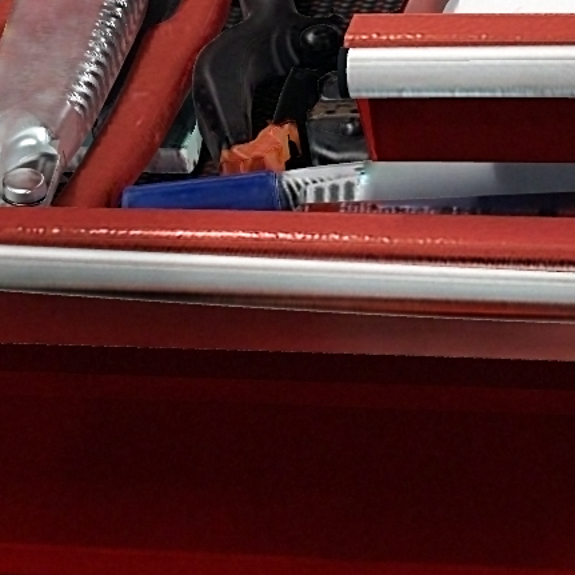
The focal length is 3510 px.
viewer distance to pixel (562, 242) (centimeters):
79.2
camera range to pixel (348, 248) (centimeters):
80.6
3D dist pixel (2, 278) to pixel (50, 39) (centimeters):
10.1
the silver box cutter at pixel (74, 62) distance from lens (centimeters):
89.7
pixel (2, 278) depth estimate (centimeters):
82.7
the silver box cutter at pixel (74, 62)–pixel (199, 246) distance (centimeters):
10.0
